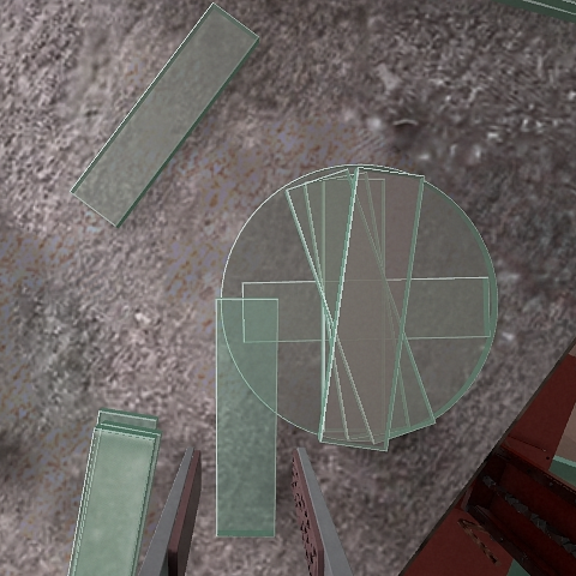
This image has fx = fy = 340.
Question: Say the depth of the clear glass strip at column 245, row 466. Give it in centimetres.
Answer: 16.8

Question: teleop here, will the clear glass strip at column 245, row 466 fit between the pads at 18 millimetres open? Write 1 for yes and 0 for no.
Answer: 0

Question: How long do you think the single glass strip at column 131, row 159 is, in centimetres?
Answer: 12.1

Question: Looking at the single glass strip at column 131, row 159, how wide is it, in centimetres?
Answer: 3.0

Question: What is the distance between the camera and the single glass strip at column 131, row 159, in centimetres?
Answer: 17.3

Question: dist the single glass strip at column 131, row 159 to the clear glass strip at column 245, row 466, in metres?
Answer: 0.164

